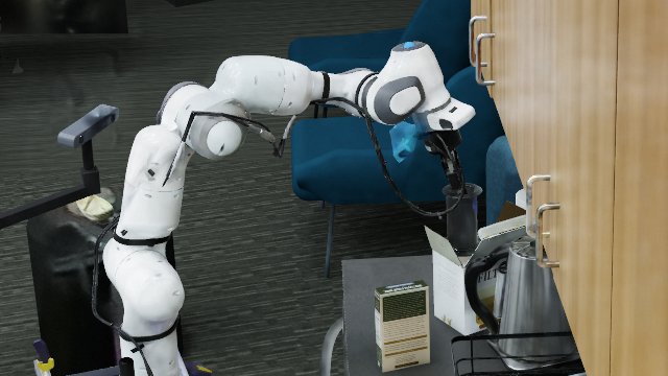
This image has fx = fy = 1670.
Question: When you look at this photo, can you tell me which of the two, the black dish rack at (473, 337) or pixel (51, 236), is positioned farther away from the camera that took it?
Answer: pixel (51, 236)

Question: Where along the depth axis is pixel (434, 265), counting from the camera?
Answer: 3.5 metres

Question: Now determine: pixel (569, 271) or pixel (291, 120), which is farther from the camera?
Answer: pixel (291, 120)

